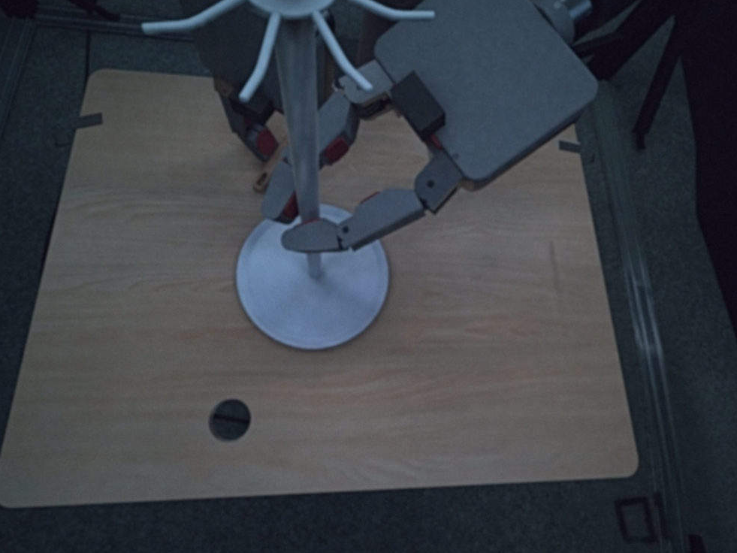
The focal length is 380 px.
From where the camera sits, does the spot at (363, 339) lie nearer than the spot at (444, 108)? no
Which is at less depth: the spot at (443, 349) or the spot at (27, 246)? the spot at (443, 349)
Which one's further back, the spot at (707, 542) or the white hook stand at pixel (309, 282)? the spot at (707, 542)
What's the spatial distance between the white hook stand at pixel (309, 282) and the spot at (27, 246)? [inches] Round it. 41 inches
